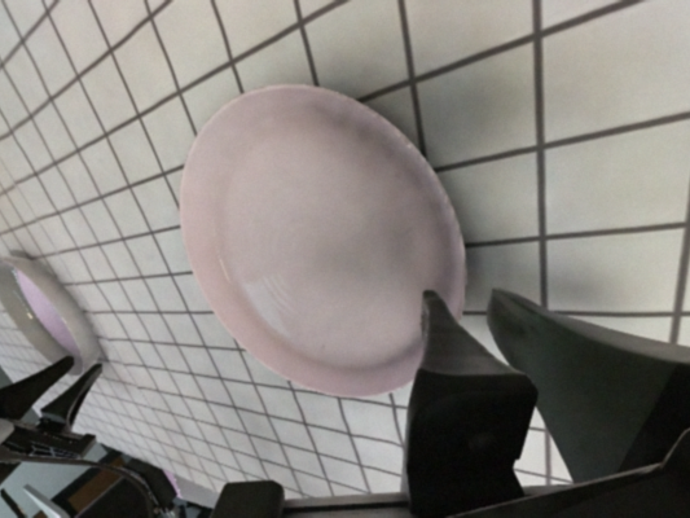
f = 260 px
Which is the closer of the two, the pink plate located at (329, 187) or the spot at (553, 53)?
=> spot at (553, 53)
Which is the closer of the two, the spot at (359, 223) or the grey plate located at (39, 306)?
=> spot at (359, 223)
Which is the closer of the two, the spot at (477, 474) or the spot at (111, 403)?
=> spot at (477, 474)
Which is the closer of the two, the spot at (407, 343) or the spot at (356, 170)?
=> spot at (356, 170)
From the camera's point of view, is the spot at (210, 487) more than 900 millimetres away? Reply YES or NO.
=> NO.
